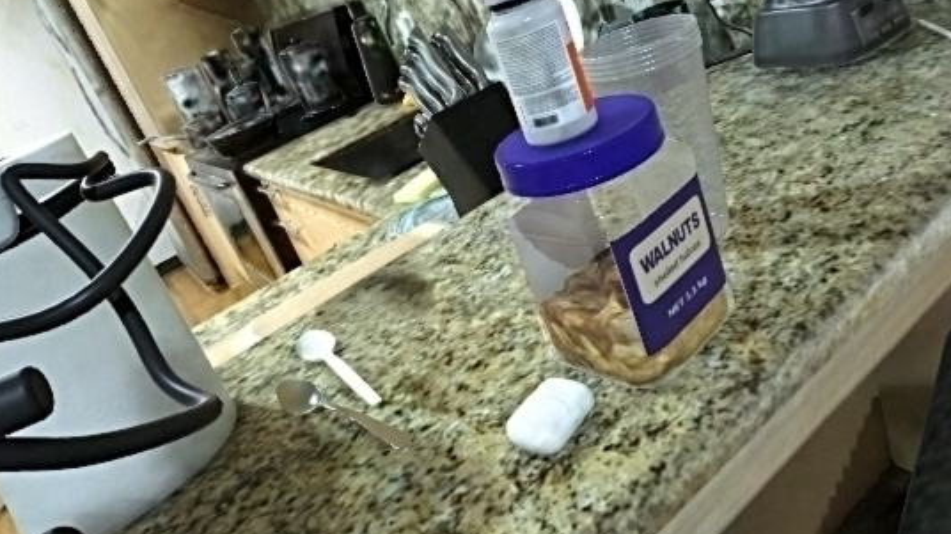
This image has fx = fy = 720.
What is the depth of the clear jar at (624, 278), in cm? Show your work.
True size ≈ 14.1 cm
Edge pixels: (594, 186), (659, 384)
Apparent size = √((659 − 594)² + (384 − 186)²) = 208 px
Depth = focal length × true size ÷ apparent size = 720 × 14.1 ÷ 208 = 48.8 cm
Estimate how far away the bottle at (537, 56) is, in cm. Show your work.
True size ≈ 9.1 cm
Edge pixels: (519, 3), (568, 141)
Apparent size = √((568 − 519)² + (141 − 3)²) = 146 px
Depth = focal length × true size ÷ apparent size = 720 × 9.1 ÷ 146 = 44.9 cm
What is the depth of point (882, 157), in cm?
66.6
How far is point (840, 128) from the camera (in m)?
0.752
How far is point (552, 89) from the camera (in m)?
0.448
